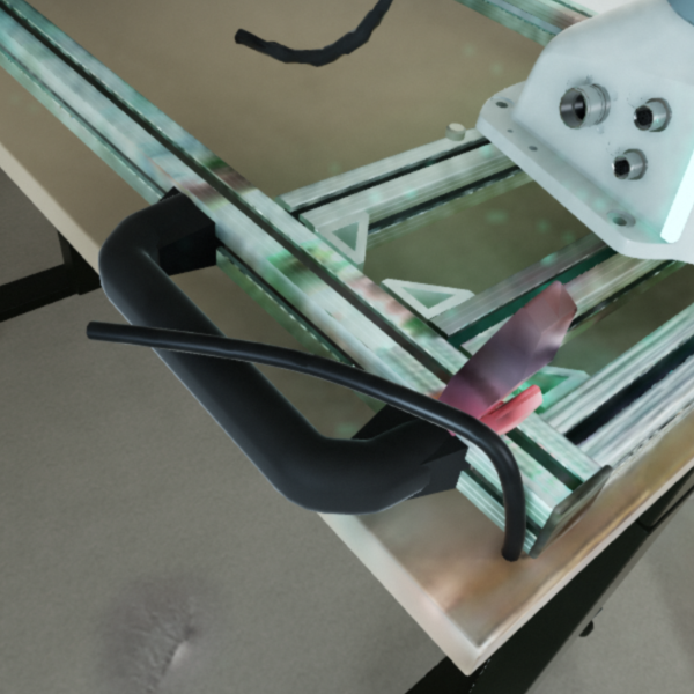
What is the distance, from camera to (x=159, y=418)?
1.418 m

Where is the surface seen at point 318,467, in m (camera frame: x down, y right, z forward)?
(0.050, -0.012, 0.304)

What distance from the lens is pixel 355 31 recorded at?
1.609 ft

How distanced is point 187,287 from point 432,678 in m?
0.800

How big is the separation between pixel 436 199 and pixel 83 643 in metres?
0.935

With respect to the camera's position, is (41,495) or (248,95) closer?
(248,95)

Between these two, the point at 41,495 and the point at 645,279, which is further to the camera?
the point at 41,495

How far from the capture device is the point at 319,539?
1.267 metres

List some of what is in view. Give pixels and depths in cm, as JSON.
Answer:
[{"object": "black cord", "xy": [156, 339], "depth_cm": 32.1}]

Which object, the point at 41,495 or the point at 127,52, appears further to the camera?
the point at 41,495

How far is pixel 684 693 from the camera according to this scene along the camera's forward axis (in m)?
1.136

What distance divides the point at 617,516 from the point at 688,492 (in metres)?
0.272

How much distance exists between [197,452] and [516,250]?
39.24 inches

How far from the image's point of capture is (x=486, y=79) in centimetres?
67.7

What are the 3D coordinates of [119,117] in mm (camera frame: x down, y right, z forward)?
(-147, -146, 481)

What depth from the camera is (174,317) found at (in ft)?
1.165

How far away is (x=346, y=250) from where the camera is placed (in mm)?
407

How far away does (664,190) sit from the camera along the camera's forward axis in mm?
400
